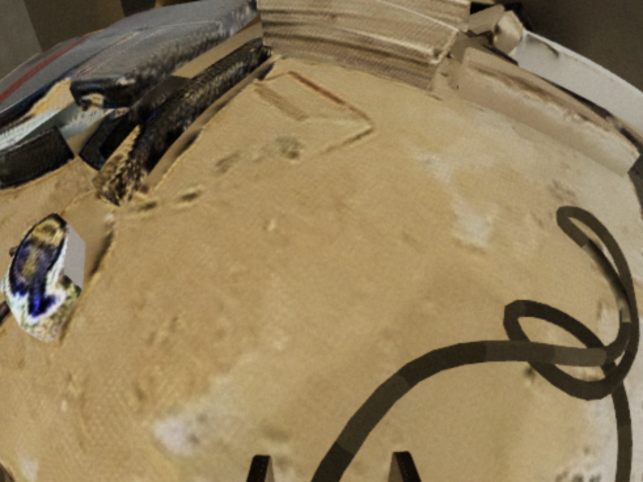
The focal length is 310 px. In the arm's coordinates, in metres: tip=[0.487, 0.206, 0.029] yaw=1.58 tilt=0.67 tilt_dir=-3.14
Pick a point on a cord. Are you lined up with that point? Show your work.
Cord: pixel (605, 360)
Where the gripper would land if lowered vertically: (330, 467)
Gap right in the picture ≈ 0.139 m
Gap up in the picture ≈ 0.026 m
Picture right, in the arm's axes = (cos(yaw), sin(yaw)) = (cos(1.58), sin(1.58)) = (-0.009, 1.000)
Picture up, in the arm's axes = (-sin(yaw), cos(yaw)) = (-1.000, -0.009)
Move = gap right × picture right + gap up × picture up = 0.139 × (-0.009, 1.000) + 0.026 × (-1.000, -0.009) = (-0.027, 0.139) m
New position = tip + move = (0.487, 0.206) + (-0.027, 0.139) = (0.460, 0.345) m
Distance to move = √((-0.027)² + 0.139²) = 0.142 m
Lined up (within 0.02 m)? 0.142 ≥ 0.02, so no
